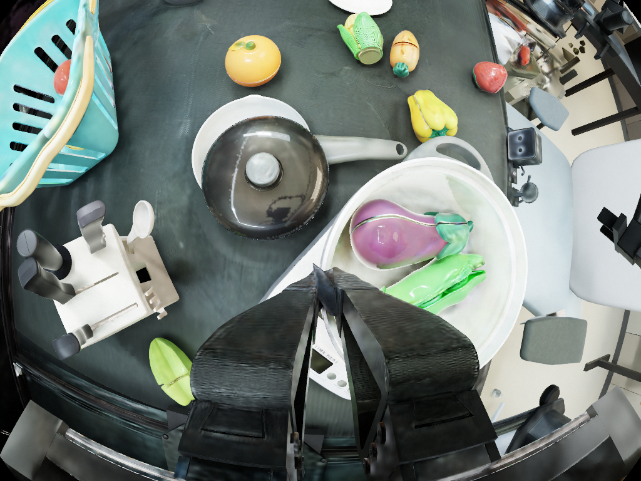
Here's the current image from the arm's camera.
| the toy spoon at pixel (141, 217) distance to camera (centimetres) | 18.2 |
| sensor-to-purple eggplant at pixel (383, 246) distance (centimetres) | 12.7 |
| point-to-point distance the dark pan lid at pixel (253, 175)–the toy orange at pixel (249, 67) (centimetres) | 11.7 |
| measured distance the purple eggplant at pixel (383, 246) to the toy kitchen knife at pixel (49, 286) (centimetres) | 18.2 |
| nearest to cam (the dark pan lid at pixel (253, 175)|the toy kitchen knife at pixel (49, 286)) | toy kitchen knife |
